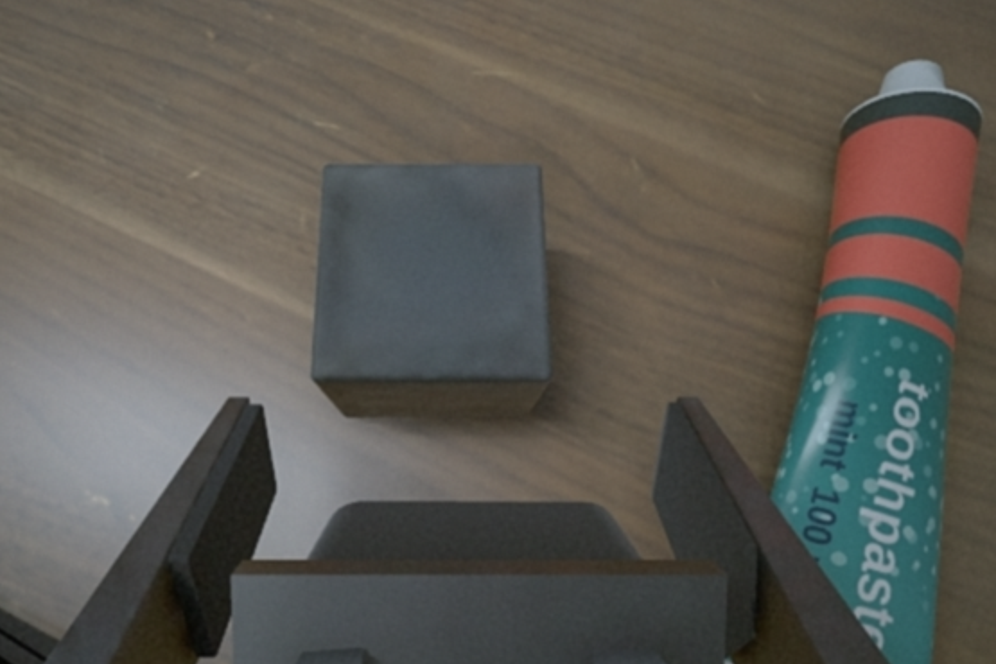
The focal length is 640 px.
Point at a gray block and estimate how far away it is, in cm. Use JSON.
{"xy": [386, 295], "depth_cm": 15.0}
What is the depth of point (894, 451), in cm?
16.2
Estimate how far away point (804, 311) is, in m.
0.201
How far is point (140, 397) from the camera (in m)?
0.191
